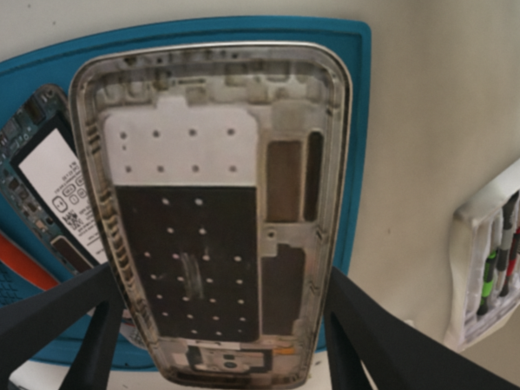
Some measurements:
Give the horizontal offset in the image from the fingertips to the black green screwdriver seen at column 488, row 272. right by 212 mm
What advance is still needed to bring the fingertips level with the black green screwdriver seen at column 488, row 272? 70 mm
What's the image-vertical offset of the black green screwdriver seen at column 488, row 272 from the gripper's line in the wrist camera? down by 85 mm
